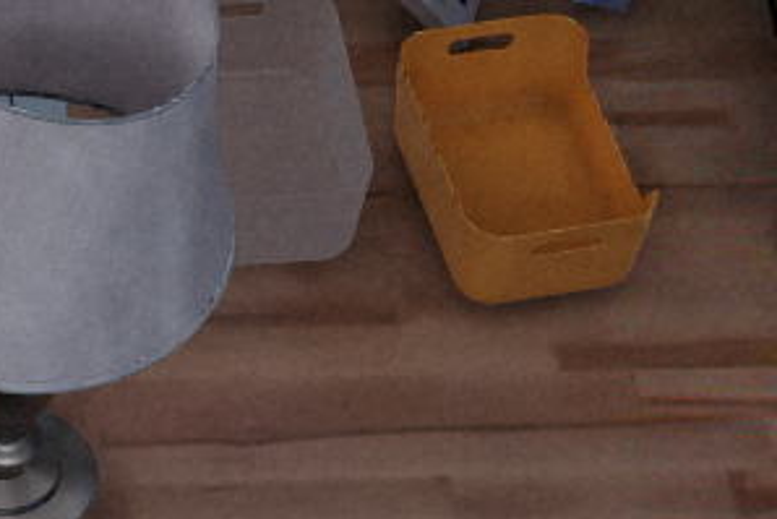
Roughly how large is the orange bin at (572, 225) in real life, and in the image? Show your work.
Actual size ≈ 21.0 cm
Edges: (469, 23), (578, 291)
Size in the image = √((578 - 469)² + (291 - 23)²) = 289 px
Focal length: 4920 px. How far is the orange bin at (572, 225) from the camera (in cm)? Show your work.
Depth = focal length · actual size / size in the image = 4920 · 21.0 / 289 = 357.5 cm
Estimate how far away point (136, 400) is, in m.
3.270
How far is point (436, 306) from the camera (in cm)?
333.5
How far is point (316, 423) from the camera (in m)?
3.265
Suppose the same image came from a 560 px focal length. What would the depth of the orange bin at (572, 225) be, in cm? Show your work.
Depth = focal length · actual size / size in the image = 560 · 21.0 / 289 = 40.7 cm
